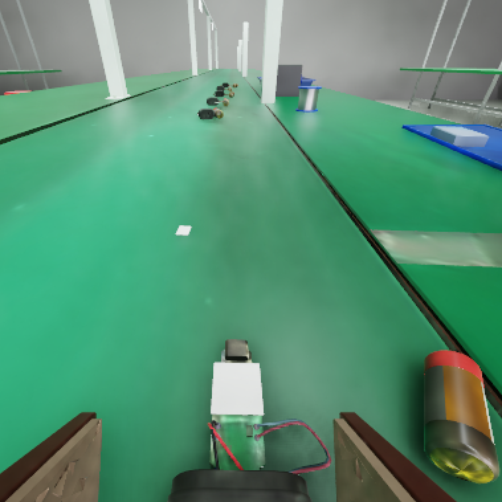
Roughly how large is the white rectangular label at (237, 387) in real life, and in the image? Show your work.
True size ≈ 1.7 cm
Opposite edges: (237, 363), (237, 414)
Size in the image = 414 - 363 = 51 px
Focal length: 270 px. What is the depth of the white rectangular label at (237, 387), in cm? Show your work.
Depth = focal length * true size / size in the image = 270 * 1.7 / 51 = 9.0 cm
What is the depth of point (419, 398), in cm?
9.6
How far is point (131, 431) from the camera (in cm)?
8.6
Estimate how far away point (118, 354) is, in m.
0.108
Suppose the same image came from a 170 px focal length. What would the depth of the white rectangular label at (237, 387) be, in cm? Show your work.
Depth = focal length * true size / size in the image = 170 * 1.7 / 51 = 5.7 cm
